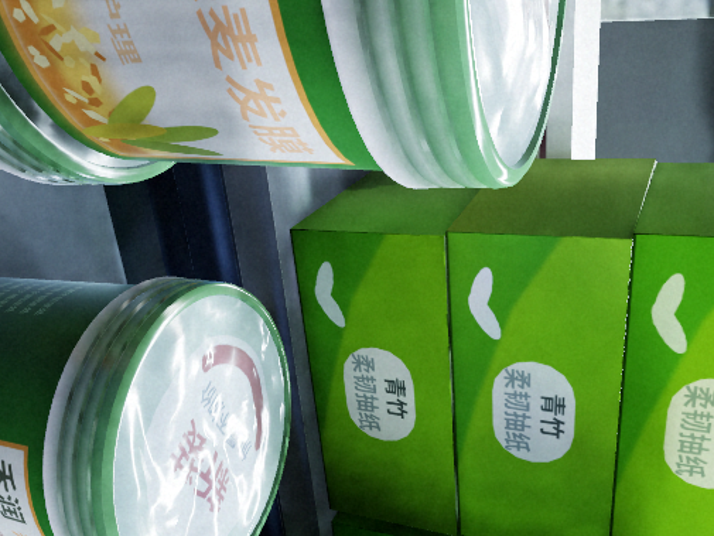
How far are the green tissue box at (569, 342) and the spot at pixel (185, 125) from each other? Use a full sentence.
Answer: The distance of the green tissue box at (569, 342) from the spot at pixel (185, 125) is about 257 millimeters.
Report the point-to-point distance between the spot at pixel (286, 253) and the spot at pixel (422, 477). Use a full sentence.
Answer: Between the spot at pixel (286, 253) and the spot at pixel (422, 477), the distance is 147 millimeters.
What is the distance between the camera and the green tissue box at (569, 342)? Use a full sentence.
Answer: The estimated depth of the green tissue box at (569, 342) from the camera is 359 millimeters.
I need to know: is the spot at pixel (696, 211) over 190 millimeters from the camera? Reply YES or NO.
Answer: YES.
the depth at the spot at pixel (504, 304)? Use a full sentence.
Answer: The spot at pixel (504, 304) sits 365 millimeters from the camera.
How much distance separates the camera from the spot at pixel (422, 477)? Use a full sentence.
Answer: The distance from the camera to the spot at pixel (422, 477) is 421 millimeters.
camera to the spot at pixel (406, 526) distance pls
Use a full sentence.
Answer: From the viewpoint of this photo, the spot at pixel (406, 526) is 453 millimeters away.
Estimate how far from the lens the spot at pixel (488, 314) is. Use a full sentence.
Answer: Looking through the camera, the spot at pixel (488, 314) is about 370 millimeters away.
